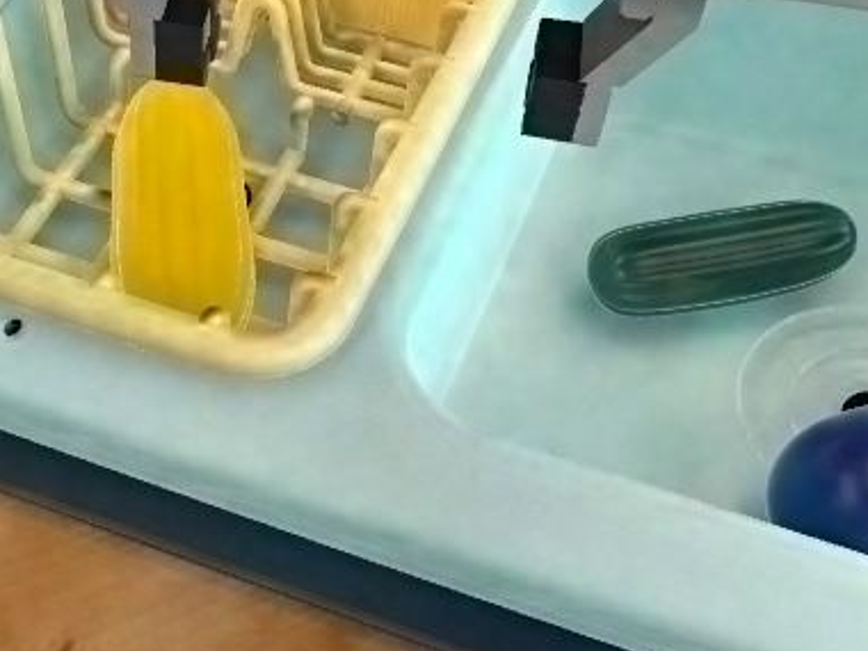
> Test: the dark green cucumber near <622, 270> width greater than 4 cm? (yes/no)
no
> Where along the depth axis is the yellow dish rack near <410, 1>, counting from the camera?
41 cm
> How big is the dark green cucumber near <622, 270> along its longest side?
7 cm
